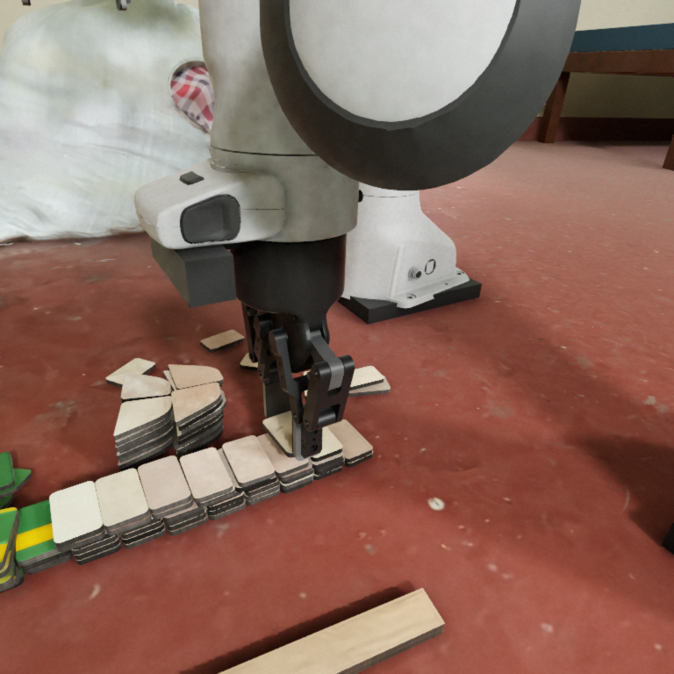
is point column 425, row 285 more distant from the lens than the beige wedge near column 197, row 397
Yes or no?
Yes

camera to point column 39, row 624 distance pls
Roughly 29.0 cm from the viewpoint.

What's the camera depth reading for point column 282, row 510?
37.1 cm or so.

